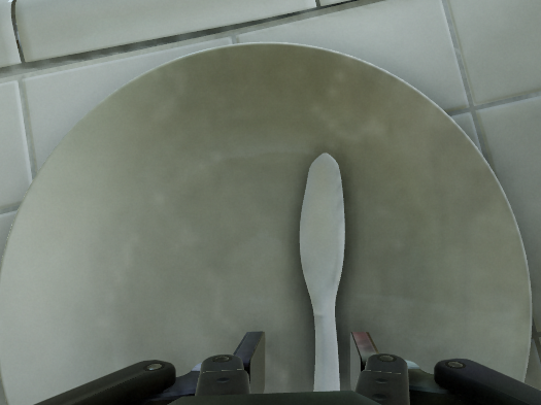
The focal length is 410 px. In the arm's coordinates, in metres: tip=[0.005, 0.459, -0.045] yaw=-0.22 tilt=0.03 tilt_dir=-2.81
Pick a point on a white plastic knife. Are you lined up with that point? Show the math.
White plastic knife: pixel (323, 292)
Where the gripper would land: (311, 338)
Gap right in the image ≈ 0.005 m
Gap up in the image ≈ 0.023 m
Image right, in the arm's axes = (cos(yaw), sin(yaw)) = (cos(-0.22), sin(-0.22)) = (0.976, -0.218)
Image up, in the arm's axes = (-sin(yaw), cos(yaw)) = (0.218, 0.976)
Move = gap right · image right + gap up · image up = 0.005 · (0.976, -0.218) + 0.023 · (0.218, 0.976) = (0.010, 0.021) m
Target = tip + move = (0.005, 0.459) + (0.010, 0.021) = (0.015, 0.480) m
Distance to move = √(0.010² + 0.021²) = 0.023 m
Lined up (within 0.02 m)? 0.023 ≥ 0.02, so no
